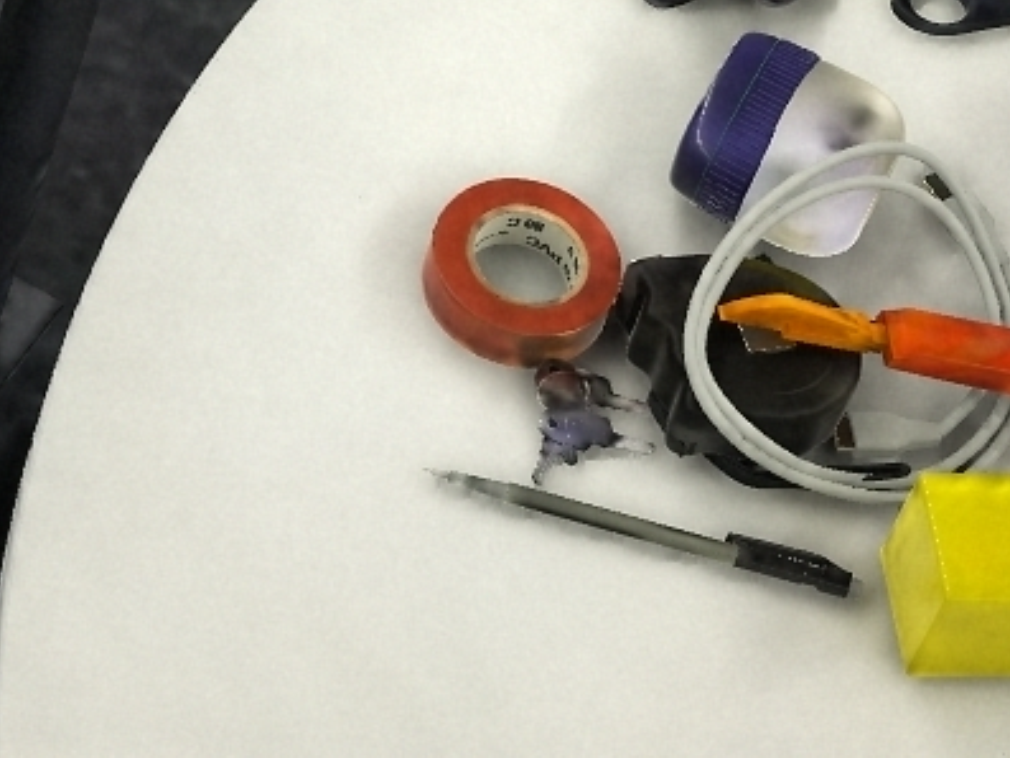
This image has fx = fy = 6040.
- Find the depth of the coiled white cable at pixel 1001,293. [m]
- 2.09 m
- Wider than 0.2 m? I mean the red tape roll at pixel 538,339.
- nope
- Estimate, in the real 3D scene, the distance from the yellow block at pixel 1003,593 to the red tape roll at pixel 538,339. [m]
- 0.18 m
